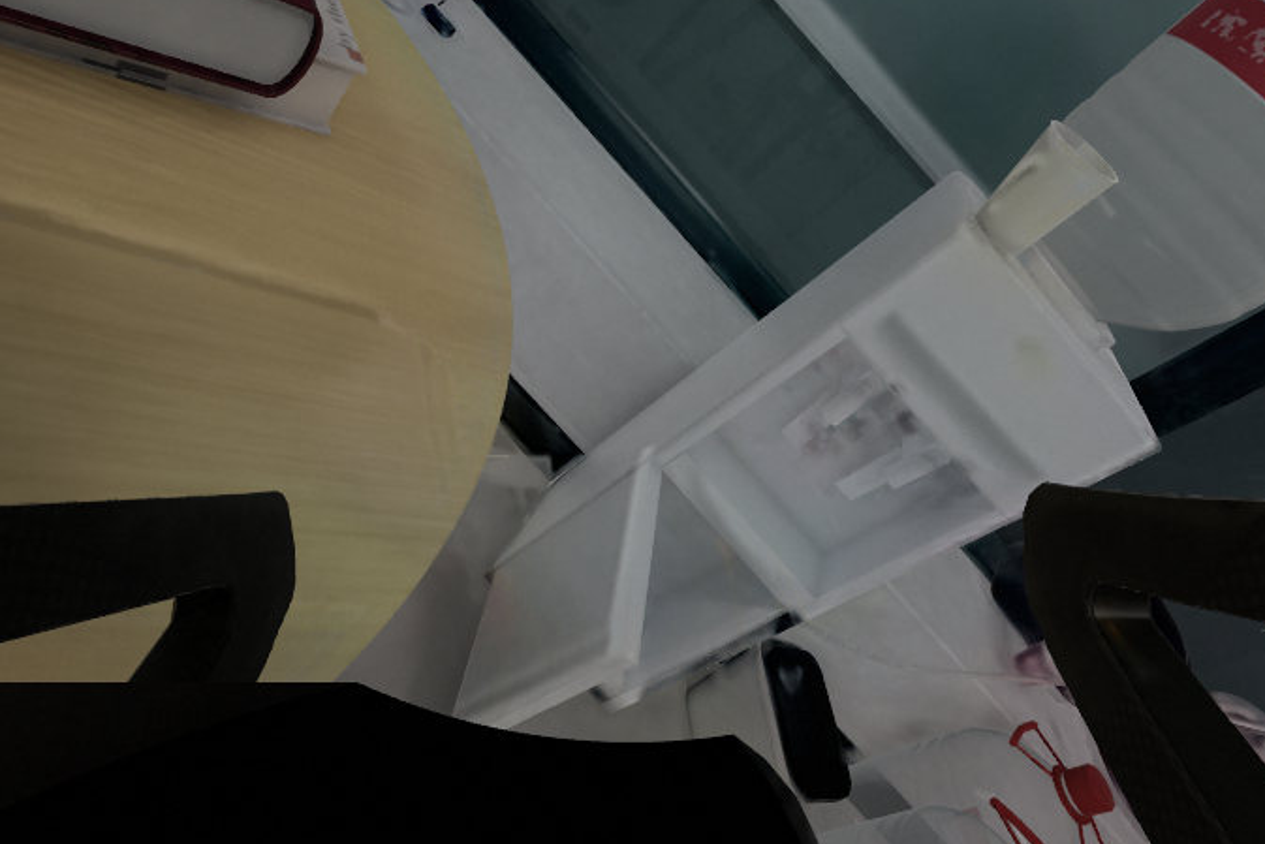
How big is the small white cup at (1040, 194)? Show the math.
True size ≈ 12.5 cm
Edge pixels: (993, 242), (1089, 145)
Size in the image = √((1089 − 993)² + (242 − 145)²) = 136 px
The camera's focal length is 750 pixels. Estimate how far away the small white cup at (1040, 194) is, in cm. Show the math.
Distance = focal length × true size / size in the image = 750 × 12.5 / 136 = 68.9 cm
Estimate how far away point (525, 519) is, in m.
1.27
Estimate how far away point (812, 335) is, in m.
0.83
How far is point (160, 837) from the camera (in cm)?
1.7
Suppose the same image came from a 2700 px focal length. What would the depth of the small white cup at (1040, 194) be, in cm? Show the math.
Distance = focal length × true size / size in the image = 2700 × 12.5 / 136 = 248.2 cm
